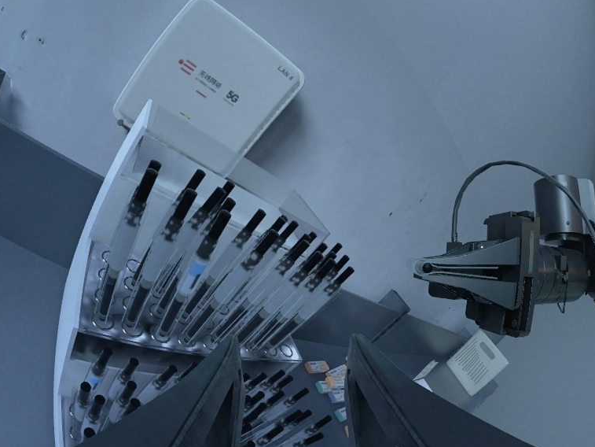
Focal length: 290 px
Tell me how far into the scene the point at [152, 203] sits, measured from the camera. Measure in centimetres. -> about 17.9 centimetres
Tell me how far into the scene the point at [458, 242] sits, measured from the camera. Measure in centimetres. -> about 27.1 centimetres
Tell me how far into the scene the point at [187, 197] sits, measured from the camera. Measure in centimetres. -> about 11.3 centimetres
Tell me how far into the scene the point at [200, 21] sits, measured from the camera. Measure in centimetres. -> about 23.7 centimetres
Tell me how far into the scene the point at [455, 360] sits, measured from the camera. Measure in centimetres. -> about 106.4 centimetres
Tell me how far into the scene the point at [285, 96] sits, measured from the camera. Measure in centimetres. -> about 32.0 centimetres
